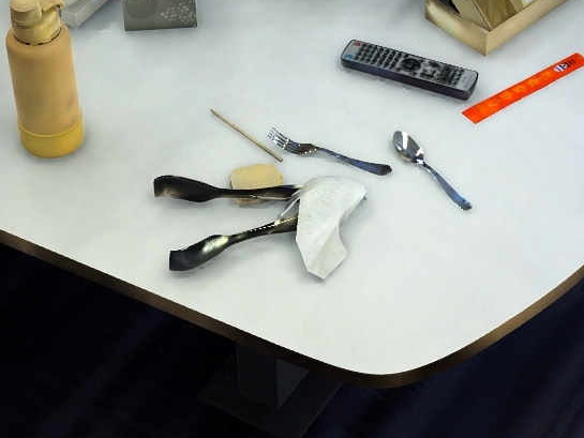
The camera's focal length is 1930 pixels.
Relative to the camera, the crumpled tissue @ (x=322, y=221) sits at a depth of 2.58 meters.
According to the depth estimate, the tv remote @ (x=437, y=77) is 2.79 meters from the camera.
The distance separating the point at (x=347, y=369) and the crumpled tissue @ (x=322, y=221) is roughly 0.23 meters.
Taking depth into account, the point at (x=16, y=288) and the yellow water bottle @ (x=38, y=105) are 0.97 meters apart.
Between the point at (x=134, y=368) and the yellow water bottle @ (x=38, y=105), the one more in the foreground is the yellow water bottle @ (x=38, y=105).
